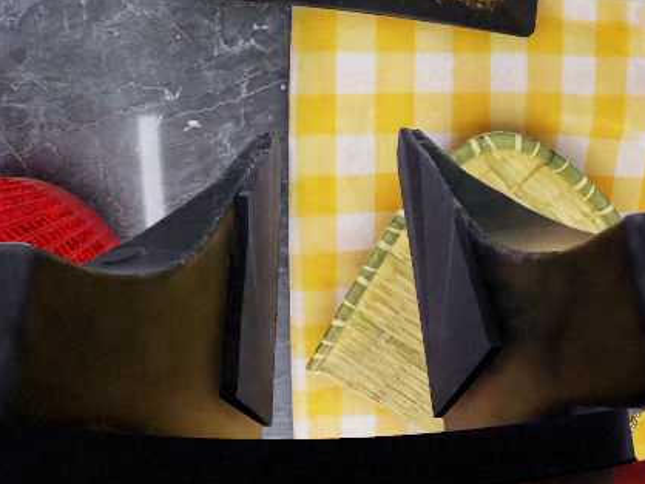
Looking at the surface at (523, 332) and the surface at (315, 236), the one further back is the surface at (315, 236).
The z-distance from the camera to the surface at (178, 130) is 36.7 cm.
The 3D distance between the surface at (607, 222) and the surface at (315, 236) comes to 19.5 cm.
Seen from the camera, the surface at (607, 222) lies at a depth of 35.1 cm.
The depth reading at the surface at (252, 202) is 10.7 cm.
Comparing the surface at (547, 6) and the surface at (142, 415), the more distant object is the surface at (547, 6).
